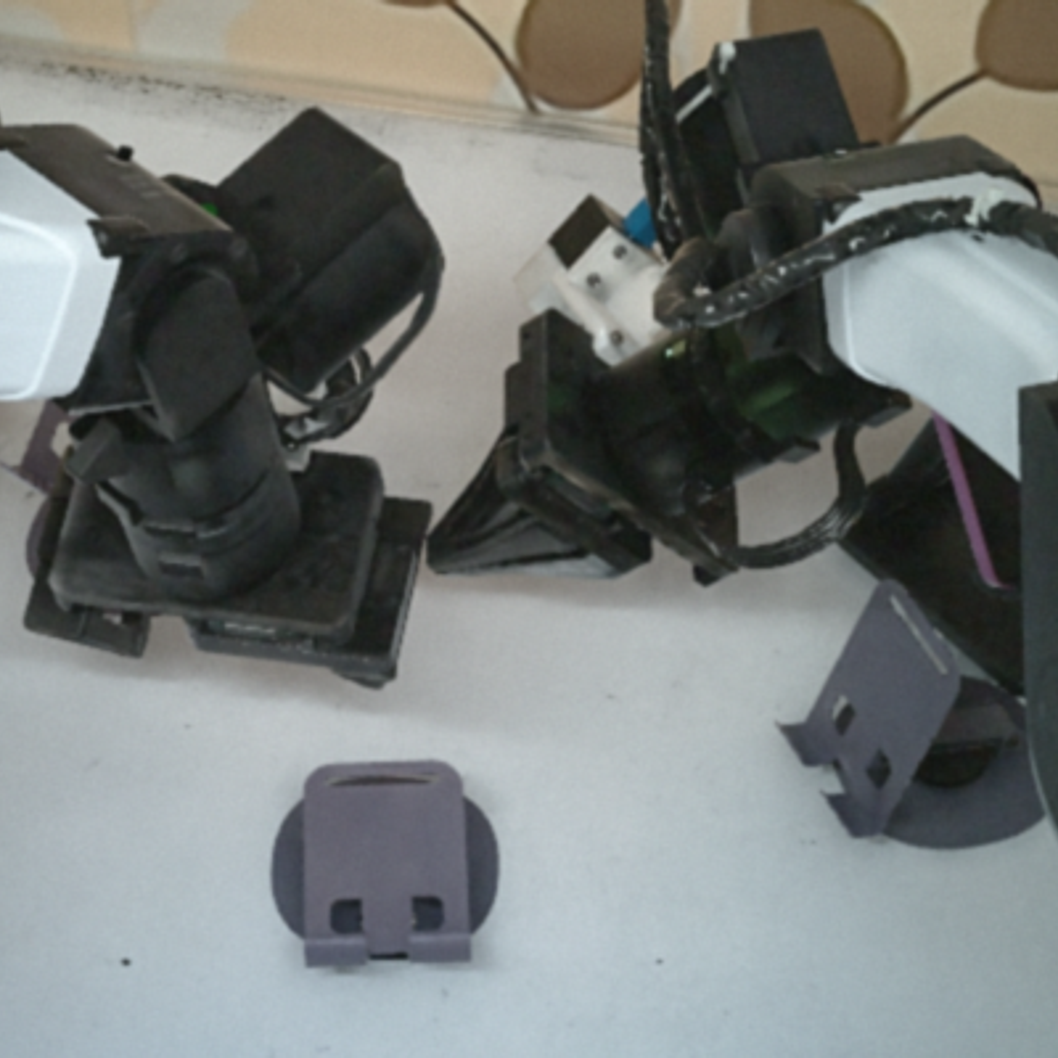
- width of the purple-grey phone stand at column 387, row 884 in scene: 8.3 cm
